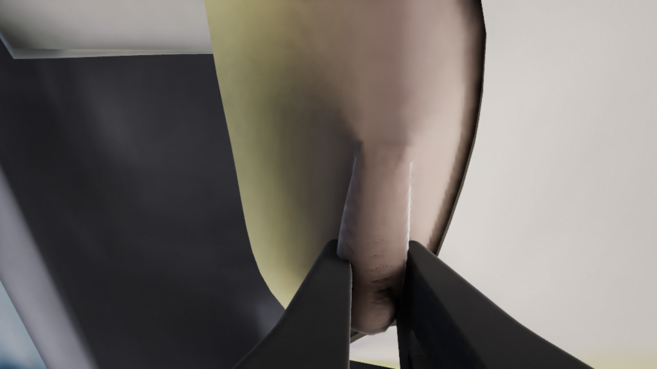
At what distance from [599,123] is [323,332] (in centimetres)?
6.1

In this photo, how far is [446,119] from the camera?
0.248 feet

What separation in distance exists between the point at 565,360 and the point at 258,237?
7.2cm

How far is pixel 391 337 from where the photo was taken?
0.116m

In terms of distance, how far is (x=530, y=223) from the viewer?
9.4cm

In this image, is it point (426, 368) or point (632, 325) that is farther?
point (632, 325)

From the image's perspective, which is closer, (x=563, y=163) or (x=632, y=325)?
(x=563, y=163)

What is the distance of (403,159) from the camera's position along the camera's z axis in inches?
2.85

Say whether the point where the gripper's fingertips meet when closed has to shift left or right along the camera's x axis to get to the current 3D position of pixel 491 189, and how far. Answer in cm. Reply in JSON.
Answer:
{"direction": "right", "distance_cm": 2.0}

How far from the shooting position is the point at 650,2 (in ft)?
0.239

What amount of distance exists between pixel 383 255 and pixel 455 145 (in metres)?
0.022

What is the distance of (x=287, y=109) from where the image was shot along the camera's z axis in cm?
8.4

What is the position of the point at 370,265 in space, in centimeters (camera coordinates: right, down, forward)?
(0.6, 1.1, 7.0)

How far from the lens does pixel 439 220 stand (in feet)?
0.286

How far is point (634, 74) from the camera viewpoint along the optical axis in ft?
0.257

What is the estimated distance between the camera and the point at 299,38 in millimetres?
79

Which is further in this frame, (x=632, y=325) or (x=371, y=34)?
(x=632, y=325)

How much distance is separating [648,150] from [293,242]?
0.065 m

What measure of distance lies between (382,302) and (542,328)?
0.060 m

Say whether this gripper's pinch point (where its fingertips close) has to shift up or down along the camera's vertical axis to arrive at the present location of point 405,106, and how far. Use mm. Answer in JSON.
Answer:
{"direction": "up", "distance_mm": 26}

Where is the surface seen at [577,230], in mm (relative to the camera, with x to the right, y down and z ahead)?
(47, 9, 97)

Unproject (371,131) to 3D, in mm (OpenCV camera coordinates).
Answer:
(6, -8, 75)

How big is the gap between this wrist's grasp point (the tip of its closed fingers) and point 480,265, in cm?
2.3

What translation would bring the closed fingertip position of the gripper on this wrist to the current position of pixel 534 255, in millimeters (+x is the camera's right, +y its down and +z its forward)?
(32, -1, 11)

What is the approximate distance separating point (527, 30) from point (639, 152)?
0.107 ft
